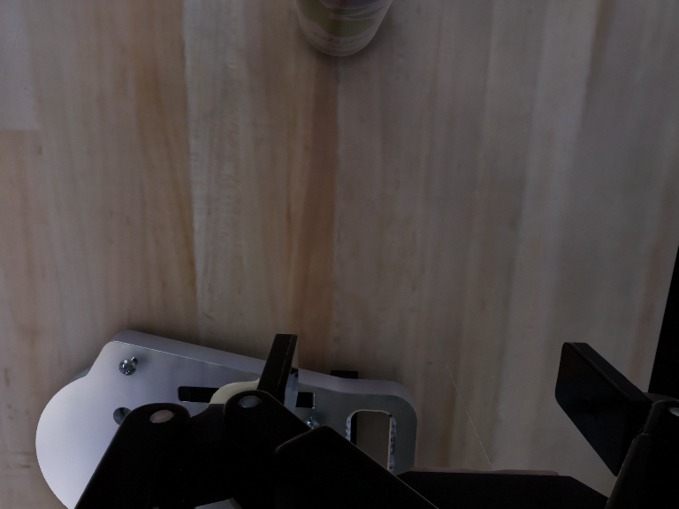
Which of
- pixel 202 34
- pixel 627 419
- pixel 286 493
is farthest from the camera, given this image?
pixel 202 34

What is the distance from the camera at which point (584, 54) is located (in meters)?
0.319

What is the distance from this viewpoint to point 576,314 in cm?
36.5

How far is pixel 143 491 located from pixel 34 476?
1.293ft

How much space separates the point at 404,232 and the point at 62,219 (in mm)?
243

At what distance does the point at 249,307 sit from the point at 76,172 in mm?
152

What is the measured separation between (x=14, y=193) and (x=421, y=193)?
0.284 m

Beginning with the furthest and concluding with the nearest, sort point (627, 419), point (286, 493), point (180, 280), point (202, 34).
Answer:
point (180, 280), point (202, 34), point (627, 419), point (286, 493)

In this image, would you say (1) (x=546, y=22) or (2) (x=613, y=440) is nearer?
(2) (x=613, y=440)

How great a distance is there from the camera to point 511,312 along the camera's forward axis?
36.2 centimetres

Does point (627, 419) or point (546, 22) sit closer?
point (627, 419)

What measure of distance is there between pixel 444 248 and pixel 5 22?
32.7 centimetres

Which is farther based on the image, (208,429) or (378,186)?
(378,186)

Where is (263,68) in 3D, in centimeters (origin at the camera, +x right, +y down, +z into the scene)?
(-5.0, -12.4, 31.3)

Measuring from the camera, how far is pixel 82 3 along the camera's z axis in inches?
11.80

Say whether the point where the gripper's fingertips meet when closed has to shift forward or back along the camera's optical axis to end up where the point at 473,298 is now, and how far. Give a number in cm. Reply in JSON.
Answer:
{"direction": "forward", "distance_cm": 19.1}

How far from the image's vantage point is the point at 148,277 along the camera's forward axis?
34.5 cm

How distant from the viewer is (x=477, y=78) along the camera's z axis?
0.320 metres

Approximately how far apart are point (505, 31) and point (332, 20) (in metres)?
0.154

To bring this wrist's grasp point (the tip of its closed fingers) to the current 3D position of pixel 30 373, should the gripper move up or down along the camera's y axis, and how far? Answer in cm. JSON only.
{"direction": "down", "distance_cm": 5.8}

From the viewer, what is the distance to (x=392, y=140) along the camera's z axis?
328mm

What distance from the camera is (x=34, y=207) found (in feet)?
1.082

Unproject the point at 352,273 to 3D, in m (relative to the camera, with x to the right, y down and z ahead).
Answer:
(0.010, 0.014, 0.350)

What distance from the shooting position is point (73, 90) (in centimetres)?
31.2

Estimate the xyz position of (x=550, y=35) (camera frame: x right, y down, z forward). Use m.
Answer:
(0.141, -0.146, 0.315)

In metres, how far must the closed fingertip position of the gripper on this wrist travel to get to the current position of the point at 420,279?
0.189

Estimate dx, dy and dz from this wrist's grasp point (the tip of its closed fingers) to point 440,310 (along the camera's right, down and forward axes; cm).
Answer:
(4.8, 1.0, 19.2)
